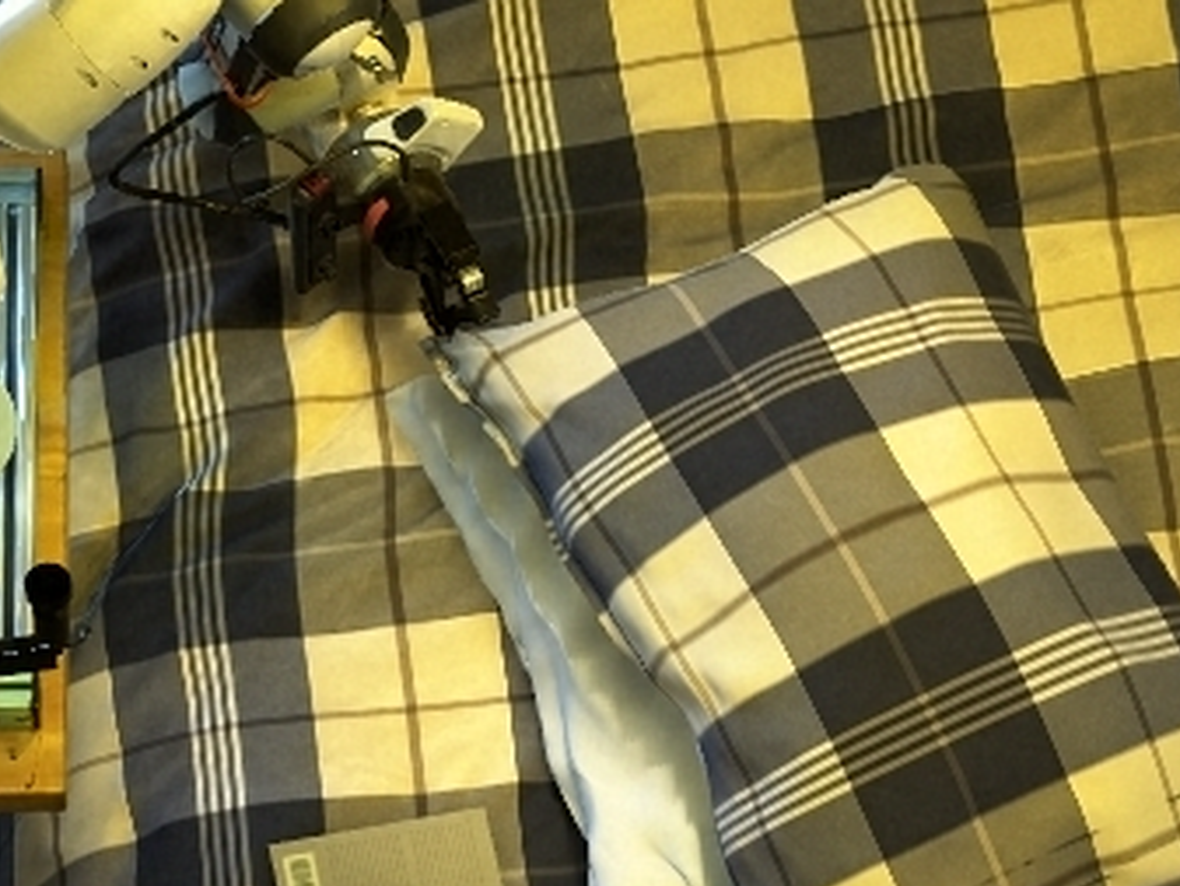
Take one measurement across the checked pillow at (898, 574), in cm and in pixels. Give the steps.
Real span ≈ 40.1 cm
Opposite edges: (665, 693), (1109, 468)
Apparent span = √((1109 − 665)² + (693 − 468)²) = 498 px
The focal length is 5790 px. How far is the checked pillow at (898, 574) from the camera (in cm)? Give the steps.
Distance = focal length × real span ÷ apparent span = 5790 × 40.1 ÷ 498 = 466.2 cm
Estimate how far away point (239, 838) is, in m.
4.522
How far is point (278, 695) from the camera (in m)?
4.593
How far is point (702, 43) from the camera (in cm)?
490.5
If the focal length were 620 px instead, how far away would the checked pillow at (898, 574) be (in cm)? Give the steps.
Distance = focal length × real span ÷ apparent span = 620 × 40.1 ÷ 498 = 49.9 cm
